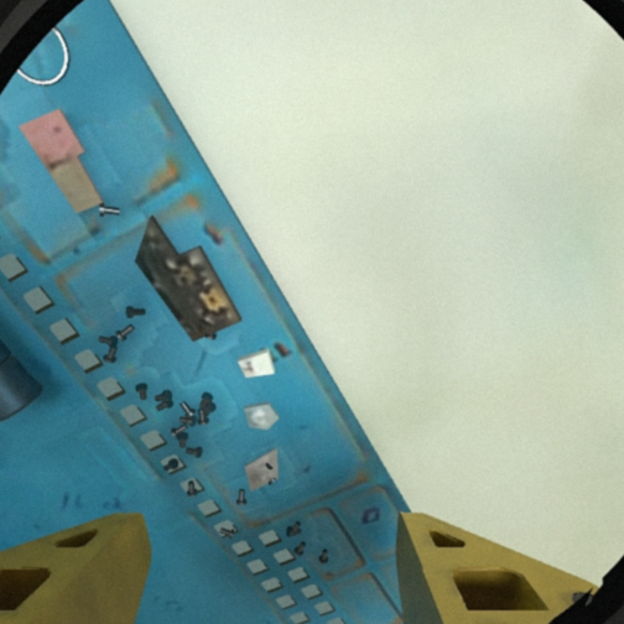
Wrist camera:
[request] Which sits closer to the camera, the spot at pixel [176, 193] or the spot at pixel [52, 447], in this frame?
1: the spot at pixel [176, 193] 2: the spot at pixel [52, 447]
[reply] 1
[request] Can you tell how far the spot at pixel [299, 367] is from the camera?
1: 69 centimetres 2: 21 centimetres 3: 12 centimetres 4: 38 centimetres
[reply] 3
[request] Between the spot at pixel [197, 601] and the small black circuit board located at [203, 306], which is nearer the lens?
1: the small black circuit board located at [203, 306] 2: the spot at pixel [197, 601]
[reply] 1
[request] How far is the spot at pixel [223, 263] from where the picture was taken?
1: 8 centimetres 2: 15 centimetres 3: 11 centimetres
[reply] 3
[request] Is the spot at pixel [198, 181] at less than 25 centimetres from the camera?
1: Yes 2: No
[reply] 1
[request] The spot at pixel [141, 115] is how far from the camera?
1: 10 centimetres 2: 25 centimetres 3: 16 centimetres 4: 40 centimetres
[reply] 1
